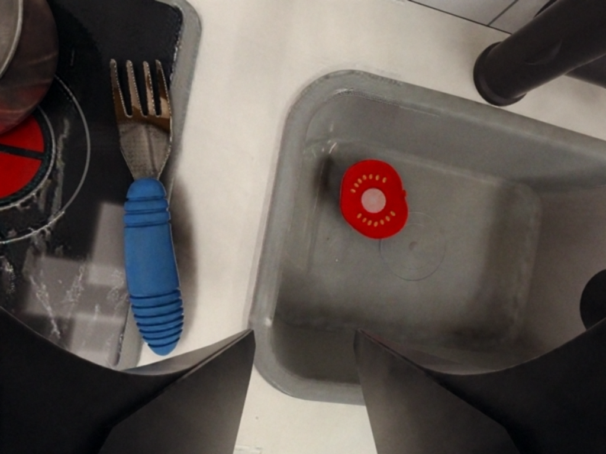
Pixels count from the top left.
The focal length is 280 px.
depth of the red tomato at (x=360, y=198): 19.9cm
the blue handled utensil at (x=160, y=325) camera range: 13.2cm
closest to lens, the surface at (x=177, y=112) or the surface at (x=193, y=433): The surface at (x=193, y=433)
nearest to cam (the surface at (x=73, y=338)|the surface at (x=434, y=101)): The surface at (x=73, y=338)
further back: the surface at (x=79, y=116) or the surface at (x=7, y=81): The surface at (x=79, y=116)
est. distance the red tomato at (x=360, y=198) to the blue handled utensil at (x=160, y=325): 14.2cm
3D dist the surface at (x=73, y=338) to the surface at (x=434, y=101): 22.3cm
